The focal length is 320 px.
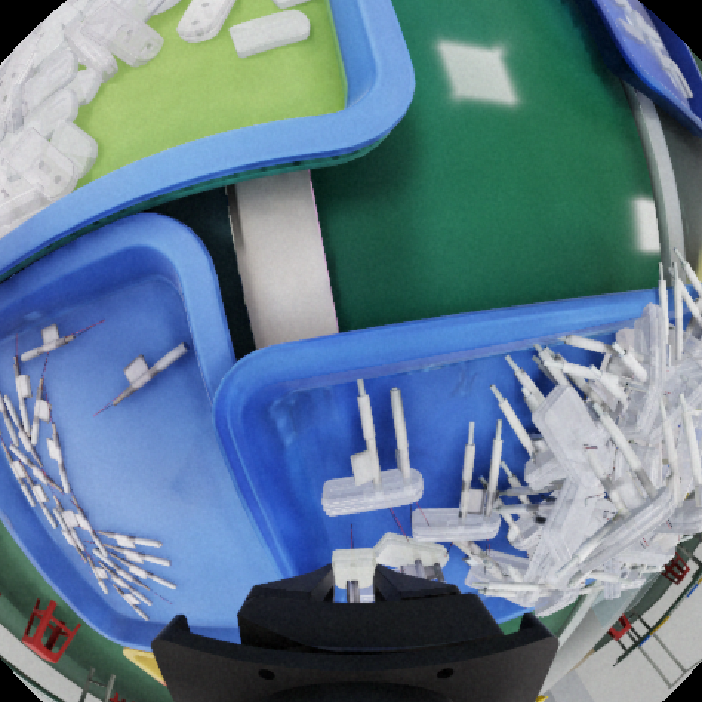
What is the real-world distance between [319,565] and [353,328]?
0.453 ft

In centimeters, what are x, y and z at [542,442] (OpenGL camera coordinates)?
(9.4, -4.4, -13.1)

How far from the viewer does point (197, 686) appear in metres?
0.04

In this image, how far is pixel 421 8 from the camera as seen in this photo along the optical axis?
0.399 ft

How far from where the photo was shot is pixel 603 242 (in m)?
0.17

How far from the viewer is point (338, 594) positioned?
0.557ft

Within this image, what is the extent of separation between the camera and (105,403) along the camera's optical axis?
0.14 metres

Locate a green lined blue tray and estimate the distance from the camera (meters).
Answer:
(366, 39), 0.079 meters

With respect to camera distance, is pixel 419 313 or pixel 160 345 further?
pixel 419 313

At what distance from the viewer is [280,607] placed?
0.07m

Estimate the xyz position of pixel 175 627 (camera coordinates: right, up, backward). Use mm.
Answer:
(-45, -69, -49)

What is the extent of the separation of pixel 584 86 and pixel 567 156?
0.09 meters

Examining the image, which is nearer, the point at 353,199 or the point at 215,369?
the point at 215,369

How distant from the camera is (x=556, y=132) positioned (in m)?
0.15

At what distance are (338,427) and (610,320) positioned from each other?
14.0 centimetres

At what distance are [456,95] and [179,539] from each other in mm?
334

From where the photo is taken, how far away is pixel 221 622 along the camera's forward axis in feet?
0.62

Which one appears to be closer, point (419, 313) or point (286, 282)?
point (286, 282)
